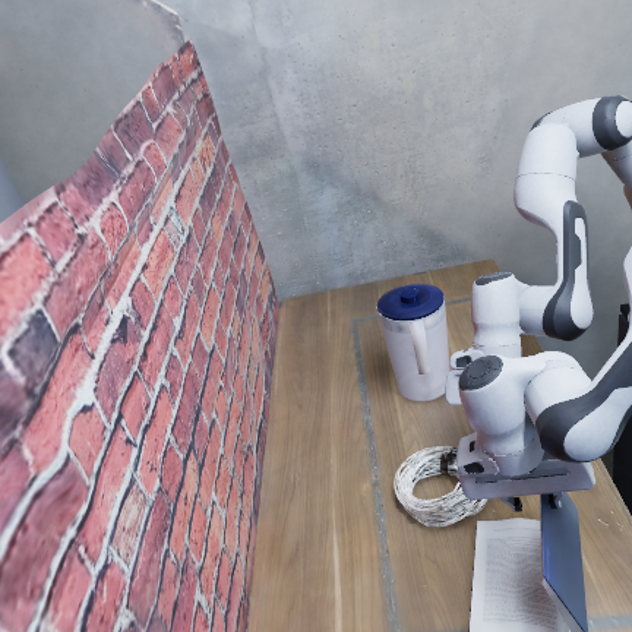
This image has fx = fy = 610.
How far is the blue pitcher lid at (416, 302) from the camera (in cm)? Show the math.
Real span ≈ 15.5 cm
Opposite edges: (377, 302), (442, 302)
Apparent span = 442 - 377 = 65 px
Depth = focal length * real span / apparent span = 610 * 15.5 / 65 = 145.5 cm
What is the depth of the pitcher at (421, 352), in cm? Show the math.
Real span ≈ 13.7 cm
Opposite edges: (390, 357), (447, 348)
Apparent span = sqrt((447 - 390)^2 + (357 - 348)^2) = 58 px
Depth = focal length * real span / apparent span = 610 * 13.7 / 58 = 144.1 cm
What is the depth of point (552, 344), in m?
2.218
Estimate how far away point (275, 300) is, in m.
2.081
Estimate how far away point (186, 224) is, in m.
1.283
